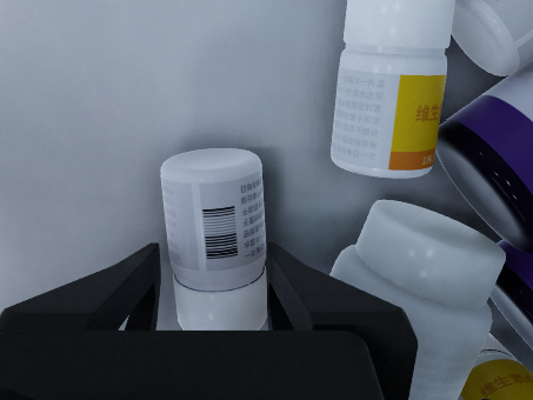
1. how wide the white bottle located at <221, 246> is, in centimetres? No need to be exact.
3 cm.
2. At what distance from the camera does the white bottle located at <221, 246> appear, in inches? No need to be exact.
6 in.
